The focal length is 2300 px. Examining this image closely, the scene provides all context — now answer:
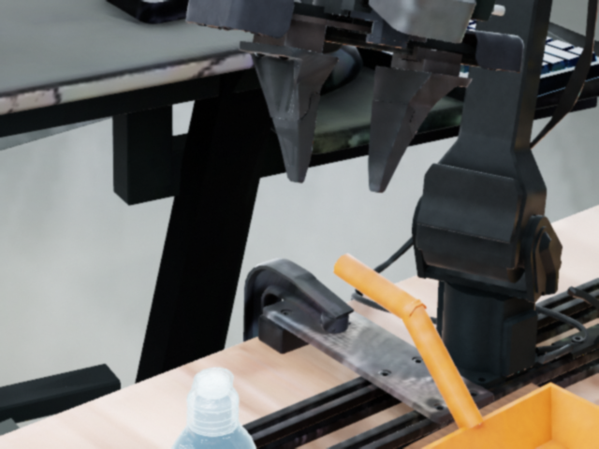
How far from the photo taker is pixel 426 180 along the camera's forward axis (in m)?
1.478

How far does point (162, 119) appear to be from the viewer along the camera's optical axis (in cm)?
182.5

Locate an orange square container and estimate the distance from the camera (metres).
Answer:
[563,417], 1.304 metres

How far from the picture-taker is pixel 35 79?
66.65 inches

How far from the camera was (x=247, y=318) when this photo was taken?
1.650 meters

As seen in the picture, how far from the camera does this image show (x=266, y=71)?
1.230m

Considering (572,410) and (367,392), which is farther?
(367,392)

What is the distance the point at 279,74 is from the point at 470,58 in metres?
0.112

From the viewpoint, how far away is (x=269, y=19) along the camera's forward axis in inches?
46.19

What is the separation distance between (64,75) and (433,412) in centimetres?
40.7

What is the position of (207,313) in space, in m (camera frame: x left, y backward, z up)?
(0.078, -1.940, -0.075)

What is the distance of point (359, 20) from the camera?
1228 mm

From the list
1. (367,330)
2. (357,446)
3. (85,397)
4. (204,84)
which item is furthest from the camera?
(85,397)

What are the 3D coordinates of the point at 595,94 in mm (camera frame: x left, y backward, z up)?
(-253, -1958, 111)

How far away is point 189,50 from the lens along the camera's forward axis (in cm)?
174.9

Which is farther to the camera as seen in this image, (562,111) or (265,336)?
(265,336)

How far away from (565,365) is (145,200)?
1.419 feet

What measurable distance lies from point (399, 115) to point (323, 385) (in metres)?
0.370
